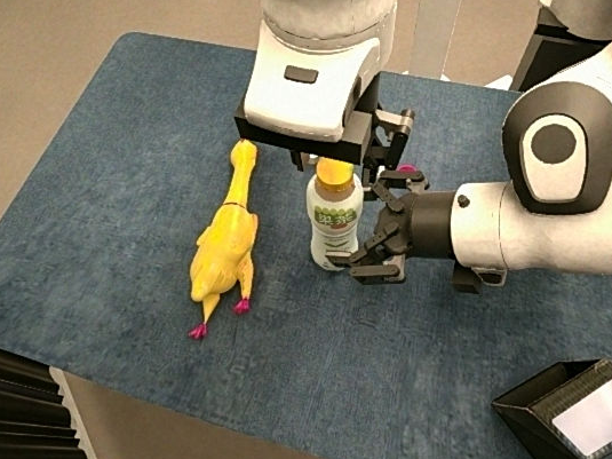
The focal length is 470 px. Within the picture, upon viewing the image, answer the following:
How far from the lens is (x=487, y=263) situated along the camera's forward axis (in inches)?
18.47

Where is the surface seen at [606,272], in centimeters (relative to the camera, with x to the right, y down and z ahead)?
(26.0, 3.7, 41.5)

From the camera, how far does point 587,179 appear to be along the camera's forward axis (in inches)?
14.71

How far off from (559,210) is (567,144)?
5.6 cm

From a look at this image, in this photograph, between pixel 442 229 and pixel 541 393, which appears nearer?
pixel 442 229

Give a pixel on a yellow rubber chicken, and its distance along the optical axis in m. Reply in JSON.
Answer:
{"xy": [233, 255], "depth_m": 0.618}

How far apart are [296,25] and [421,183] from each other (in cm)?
32.6

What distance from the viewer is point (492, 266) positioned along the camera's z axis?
1.544 feet

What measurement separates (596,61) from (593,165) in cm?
14.9

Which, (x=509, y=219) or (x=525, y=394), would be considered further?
(x=525, y=394)

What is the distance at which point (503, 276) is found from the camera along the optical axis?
1.669ft

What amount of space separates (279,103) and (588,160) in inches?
9.81

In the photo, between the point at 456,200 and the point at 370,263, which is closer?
the point at 456,200

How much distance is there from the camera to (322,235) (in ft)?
1.872

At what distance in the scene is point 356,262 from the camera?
1.799 ft

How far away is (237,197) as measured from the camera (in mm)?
679

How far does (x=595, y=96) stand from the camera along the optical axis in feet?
1.206

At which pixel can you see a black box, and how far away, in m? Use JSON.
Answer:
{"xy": [586, 425], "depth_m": 0.461}

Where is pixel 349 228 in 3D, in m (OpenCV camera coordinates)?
(0.050, -0.002, 0.546)
